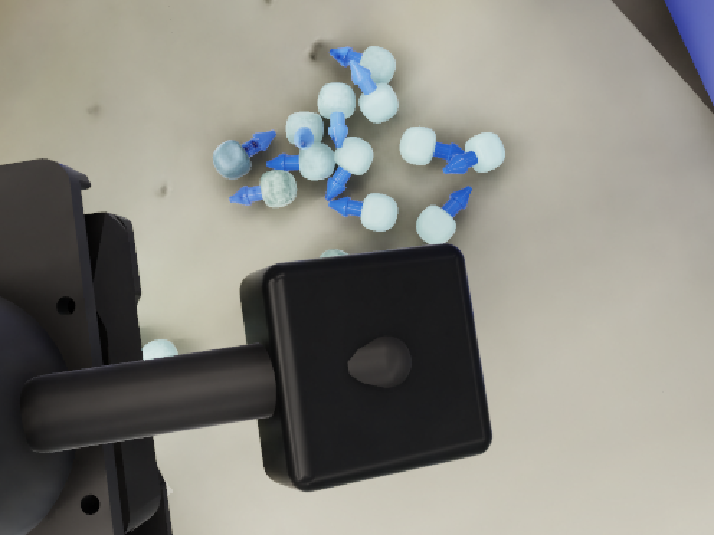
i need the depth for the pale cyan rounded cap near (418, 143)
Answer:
About 31.3 cm
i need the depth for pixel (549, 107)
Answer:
About 32.0 cm
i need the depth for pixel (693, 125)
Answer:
About 31.5 cm
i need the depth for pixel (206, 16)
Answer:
About 33.2 cm
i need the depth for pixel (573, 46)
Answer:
About 32.0 cm
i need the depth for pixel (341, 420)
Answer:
About 17.1 cm
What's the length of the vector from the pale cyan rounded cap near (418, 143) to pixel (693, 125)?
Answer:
About 9.3 cm
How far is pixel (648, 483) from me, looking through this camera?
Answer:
About 31.2 cm
